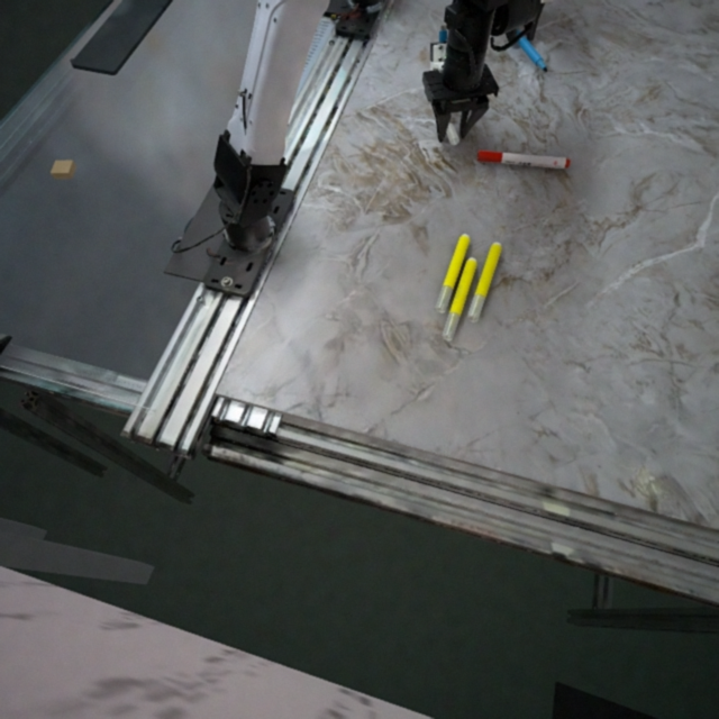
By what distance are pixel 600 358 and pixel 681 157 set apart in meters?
0.416

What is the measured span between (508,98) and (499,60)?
0.107m

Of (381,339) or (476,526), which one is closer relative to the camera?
(476,526)

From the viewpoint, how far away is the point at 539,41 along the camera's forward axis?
3.129ft

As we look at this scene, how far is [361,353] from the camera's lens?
66.0cm

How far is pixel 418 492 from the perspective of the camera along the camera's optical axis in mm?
618

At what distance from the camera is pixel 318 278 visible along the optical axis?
2.346ft

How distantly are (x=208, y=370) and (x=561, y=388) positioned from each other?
1.480 feet

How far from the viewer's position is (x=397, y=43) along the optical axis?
37.71 inches

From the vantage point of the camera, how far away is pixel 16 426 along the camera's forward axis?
1049 millimetres

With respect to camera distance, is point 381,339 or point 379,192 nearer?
point 381,339

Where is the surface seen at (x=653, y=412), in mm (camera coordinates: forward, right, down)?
(616, 360, 65)

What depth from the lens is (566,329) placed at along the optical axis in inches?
26.40

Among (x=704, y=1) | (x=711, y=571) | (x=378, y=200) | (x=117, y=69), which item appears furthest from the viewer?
(x=704, y=1)

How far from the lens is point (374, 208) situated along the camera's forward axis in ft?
2.533

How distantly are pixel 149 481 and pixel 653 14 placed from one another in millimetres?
1409

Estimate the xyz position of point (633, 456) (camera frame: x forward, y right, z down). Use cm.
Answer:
(59.2, 32.2, 11.4)

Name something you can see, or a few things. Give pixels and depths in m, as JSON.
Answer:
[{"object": "flat dark panel", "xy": [114, 35], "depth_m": 0.966}, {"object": "yellow pen", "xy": [457, 308], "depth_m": 0.670}]
